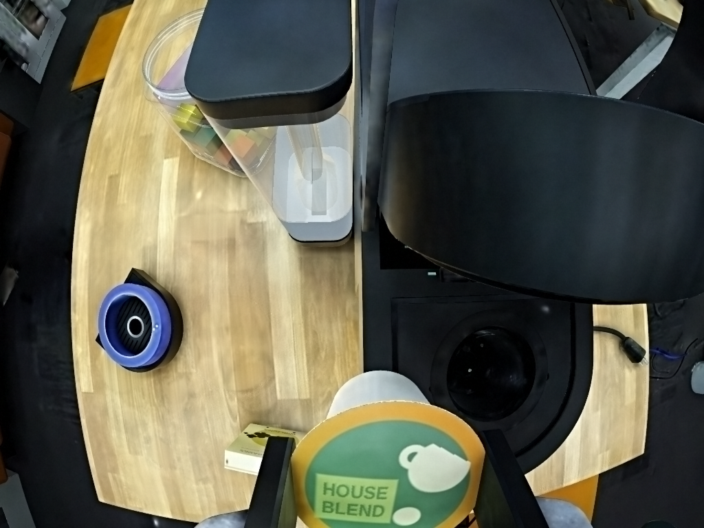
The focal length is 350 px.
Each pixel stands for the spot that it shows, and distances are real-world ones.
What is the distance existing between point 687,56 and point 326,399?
440 millimetres

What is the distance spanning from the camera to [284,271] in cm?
42.8

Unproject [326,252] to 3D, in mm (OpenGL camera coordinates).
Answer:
(-31, 14, -432)

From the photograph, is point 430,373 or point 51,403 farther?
point 51,403

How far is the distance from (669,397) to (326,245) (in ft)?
5.857

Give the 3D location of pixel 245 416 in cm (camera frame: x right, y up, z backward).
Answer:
(-13.5, -19.2, -40.0)

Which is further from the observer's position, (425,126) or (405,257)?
(405,257)

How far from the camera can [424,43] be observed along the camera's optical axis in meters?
0.133

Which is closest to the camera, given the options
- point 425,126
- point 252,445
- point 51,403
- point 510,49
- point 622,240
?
point 622,240

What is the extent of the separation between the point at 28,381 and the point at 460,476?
75.90 inches

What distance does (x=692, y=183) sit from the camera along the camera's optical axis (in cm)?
4.0

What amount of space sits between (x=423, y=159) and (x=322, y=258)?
0.364m

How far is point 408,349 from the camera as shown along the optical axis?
14.9 cm

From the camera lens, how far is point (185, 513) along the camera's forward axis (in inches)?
14.76

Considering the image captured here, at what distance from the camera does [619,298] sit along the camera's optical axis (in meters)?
0.050

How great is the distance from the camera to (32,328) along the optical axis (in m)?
1.129

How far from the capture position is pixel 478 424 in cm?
14.3
